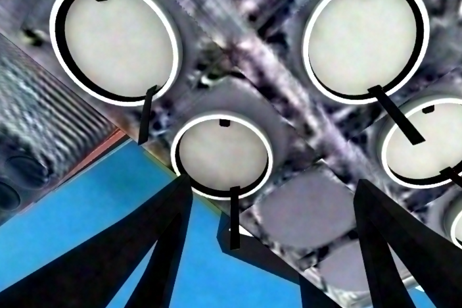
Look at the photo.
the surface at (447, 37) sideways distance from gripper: 7.0 centimeters right
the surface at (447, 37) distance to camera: 10.8 centimeters
